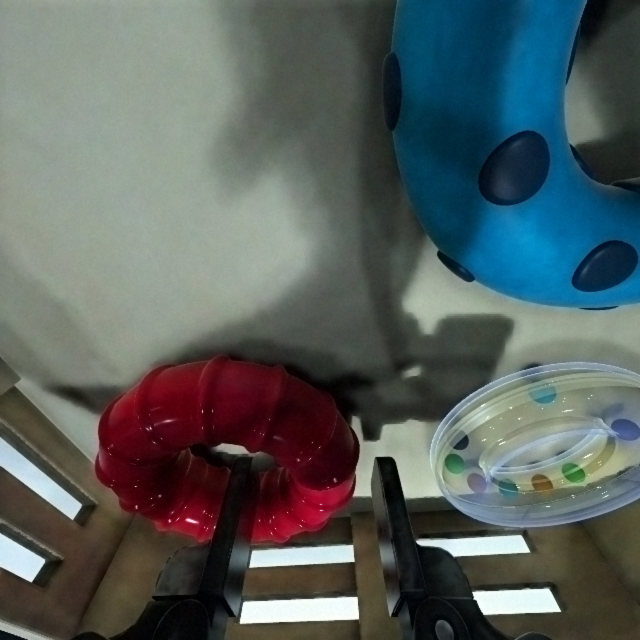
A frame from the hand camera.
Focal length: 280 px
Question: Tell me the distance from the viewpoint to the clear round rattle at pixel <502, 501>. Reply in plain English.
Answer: 11.1 cm.

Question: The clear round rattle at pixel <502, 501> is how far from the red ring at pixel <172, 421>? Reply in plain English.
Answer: It comes to 12.7 cm.

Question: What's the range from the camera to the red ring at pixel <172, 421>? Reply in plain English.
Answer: Estimated at 7.8 cm.

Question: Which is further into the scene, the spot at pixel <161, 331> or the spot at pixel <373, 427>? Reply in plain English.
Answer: That would be the spot at pixel <373, 427>.

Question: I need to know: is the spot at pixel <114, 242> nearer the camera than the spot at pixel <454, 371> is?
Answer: Yep

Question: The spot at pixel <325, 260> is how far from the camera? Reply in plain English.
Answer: Looks like 7.9 cm.

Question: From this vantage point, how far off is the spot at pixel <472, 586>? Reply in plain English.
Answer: Roughly 12.7 cm from the viewpoint.

